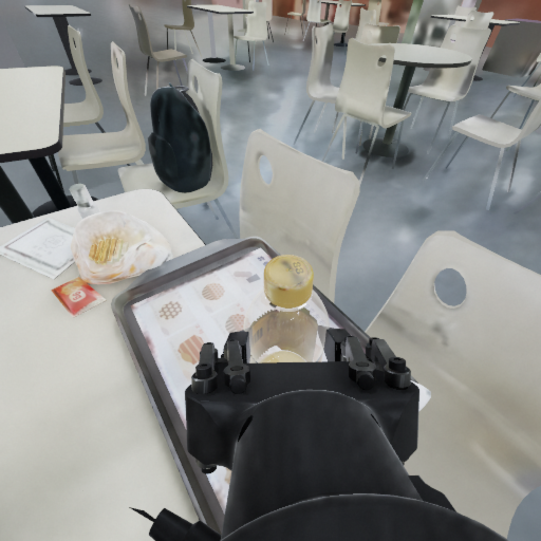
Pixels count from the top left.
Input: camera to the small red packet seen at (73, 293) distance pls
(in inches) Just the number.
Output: 19.5
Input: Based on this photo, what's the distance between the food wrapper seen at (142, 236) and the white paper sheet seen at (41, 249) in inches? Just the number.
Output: 8.1
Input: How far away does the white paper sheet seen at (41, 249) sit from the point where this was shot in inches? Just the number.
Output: 22.8
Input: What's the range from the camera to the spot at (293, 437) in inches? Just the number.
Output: 2.7
